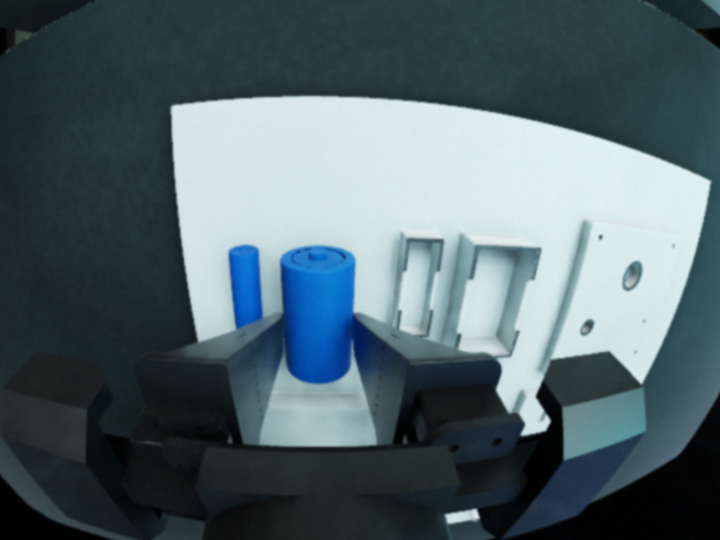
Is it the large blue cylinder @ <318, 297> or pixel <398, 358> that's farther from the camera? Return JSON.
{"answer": "large blue cylinder @ <318, 297>"}

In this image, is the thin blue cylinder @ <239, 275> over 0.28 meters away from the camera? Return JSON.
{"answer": false}

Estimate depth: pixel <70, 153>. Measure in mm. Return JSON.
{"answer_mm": 136}

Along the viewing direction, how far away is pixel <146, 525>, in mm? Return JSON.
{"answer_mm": 69}

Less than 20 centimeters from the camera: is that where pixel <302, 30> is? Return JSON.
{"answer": true}

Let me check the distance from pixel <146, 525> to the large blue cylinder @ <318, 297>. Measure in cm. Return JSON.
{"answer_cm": 10.6}

